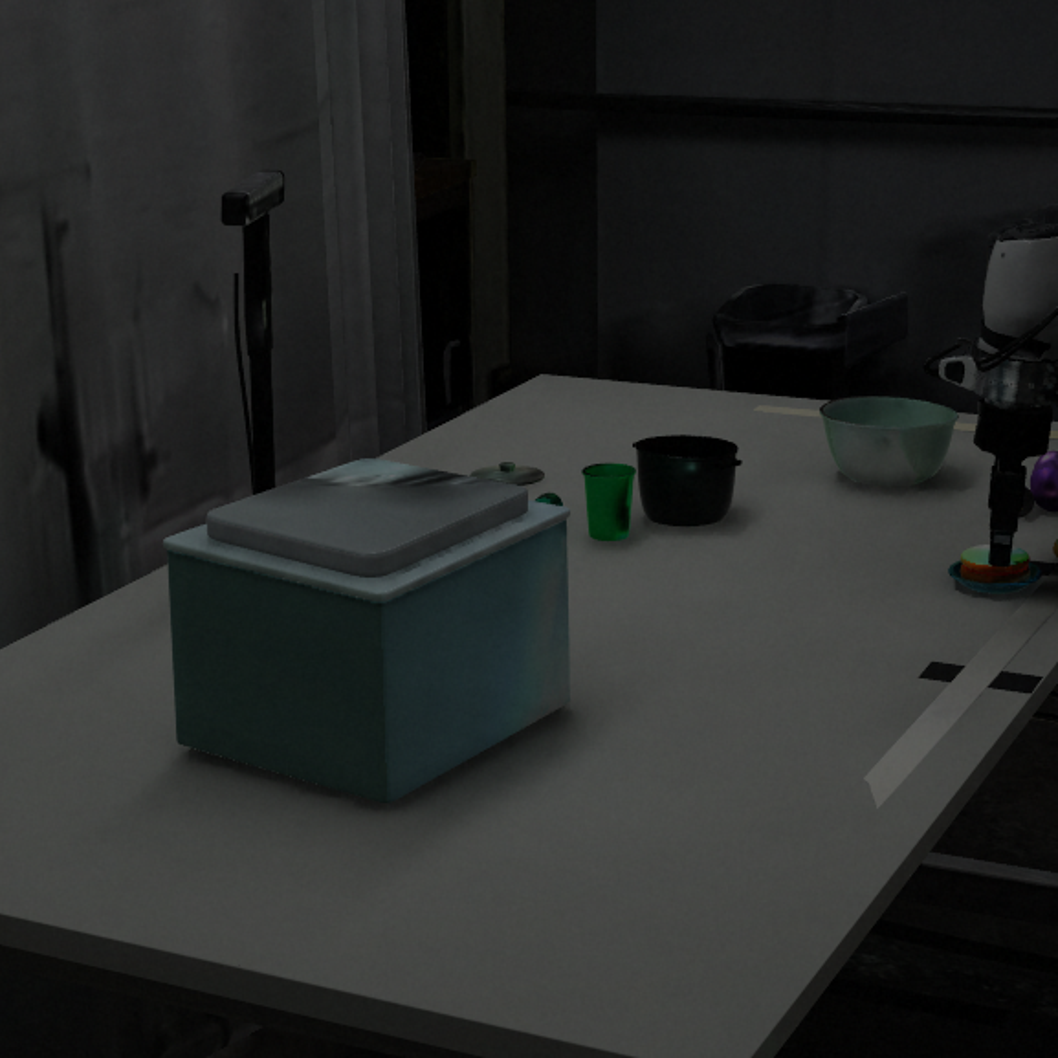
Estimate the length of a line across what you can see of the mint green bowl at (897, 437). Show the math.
Real span ≈ 14.5 cm
Edge pixels: (826, 440), (951, 440)
Span in the image = 951 − 826 = 125 px
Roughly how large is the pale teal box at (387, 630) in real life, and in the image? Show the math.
Real span ≈ 36.6 cm
Edge pixels: (170, 630), (568, 630)
Span in the image = 568 − 170 = 398 px
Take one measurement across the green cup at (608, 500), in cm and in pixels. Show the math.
Real span ≈ 9.1 cm
Edge pixels: (608, 463), (608, 540)
Span in the image = 540 − 463 = 77 px
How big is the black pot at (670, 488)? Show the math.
Real span ≈ 10.9 cm
Edge pixels: (638, 480), (734, 480)
Span in the image = 734 − 638 = 96 px
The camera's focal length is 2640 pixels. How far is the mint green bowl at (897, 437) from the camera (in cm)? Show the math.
Depth = focal length × real span ÷ span in the image = 2640 × 14.5 ÷ 125 = 306.2 cm
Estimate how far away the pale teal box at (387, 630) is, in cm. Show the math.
Depth = focal length × real span ÷ span in the image = 2640 × 36.6 ÷ 398 = 242.8 cm
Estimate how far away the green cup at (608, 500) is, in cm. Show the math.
Depth = focal length × real span ÷ span in the image = 2640 × 9.1 ÷ 77 = 312.0 cm
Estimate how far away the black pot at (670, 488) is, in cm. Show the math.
Depth = focal length × real span ÷ span in the image = 2640 × 10.9 ÷ 96 = 299.8 cm
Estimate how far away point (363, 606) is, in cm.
219.0
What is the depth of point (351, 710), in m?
2.22
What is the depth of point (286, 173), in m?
3.38
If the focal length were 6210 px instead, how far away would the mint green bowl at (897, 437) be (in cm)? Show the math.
Depth = focal length × real span ÷ span in the image = 6210 × 14.5 ÷ 125 = 720.4 cm
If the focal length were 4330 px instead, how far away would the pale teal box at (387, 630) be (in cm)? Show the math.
Depth = focal length × real span ÷ span in the image = 4330 × 36.6 ÷ 398 = 398.2 cm
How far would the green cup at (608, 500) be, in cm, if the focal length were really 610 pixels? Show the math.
Depth = focal length × real span ÷ span in the image = 610 × 9.1 ÷ 77 = 72.1 cm
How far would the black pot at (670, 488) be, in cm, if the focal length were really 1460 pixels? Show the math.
Depth = focal length × real span ÷ span in the image = 1460 × 10.9 ÷ 96 = 165.8 cm
